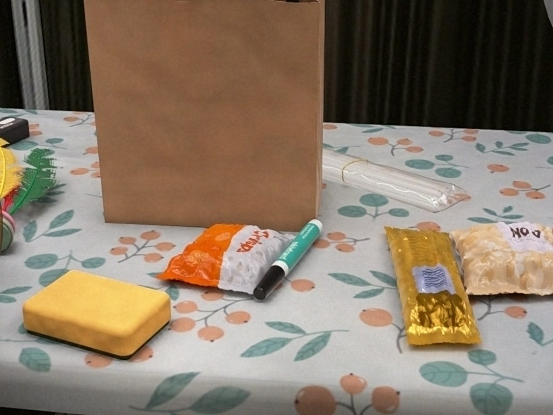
- length the yellow sponge please
Round it.
- 11 cm
- Tell me which of the gold snack package and the white straws sits nearer to the lens.
- the gold snack package
- How far back from the lens is the green marker seen at (293, 258)? Round it.
- 80 cm
- Which is nearest the camera out of the beige snack bag seen at (516, 263) and the colourful feather toy?
- the beige snack bag
- How far do you reckon the gold snack package seen at (453, 318) is from the beige snack bag seen at (516, 263)? Round it.
- 10 cm
